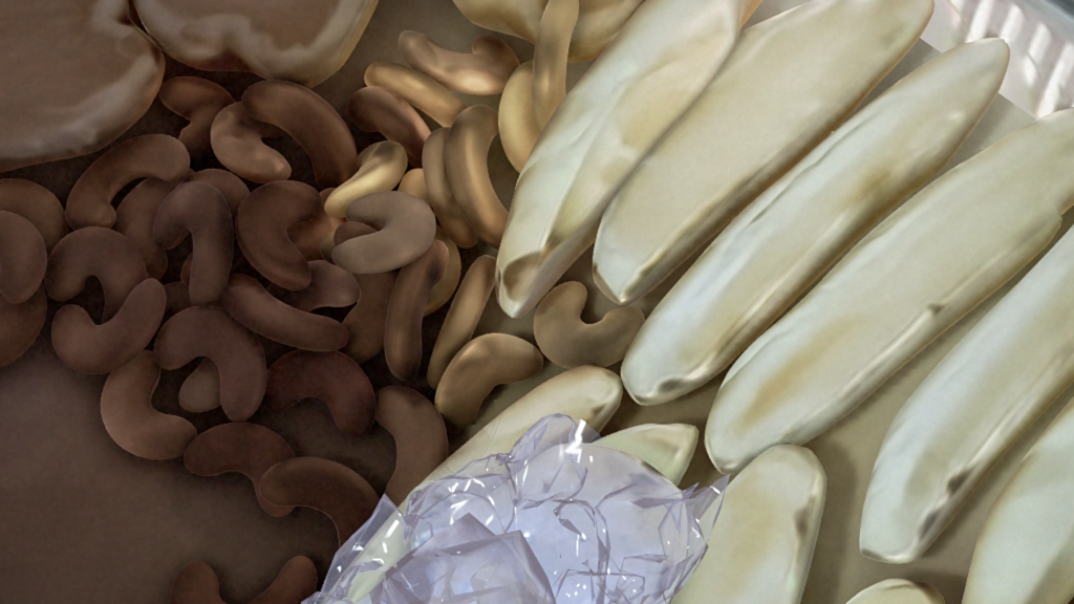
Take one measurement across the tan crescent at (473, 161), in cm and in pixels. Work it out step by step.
Physical size ~ 9.6 cm
Endpoints: (468, 107), (482, 240)
Size in the image = sqrt((482 - 468)**2 + (240 - 107)**2) = 134 px
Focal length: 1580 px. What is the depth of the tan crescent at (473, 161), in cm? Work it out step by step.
Depth = focal length * physical size / size in the image = 1580 * 9.6 / 134 = 113.2 cm
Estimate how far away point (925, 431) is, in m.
0.954
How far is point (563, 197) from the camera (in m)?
1.019
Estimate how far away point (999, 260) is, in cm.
101.7
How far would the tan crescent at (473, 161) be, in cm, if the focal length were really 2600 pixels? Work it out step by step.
Depth = focal length * physical size / size in the image = 2600 * 9.6 / 134 = 186.3 cm
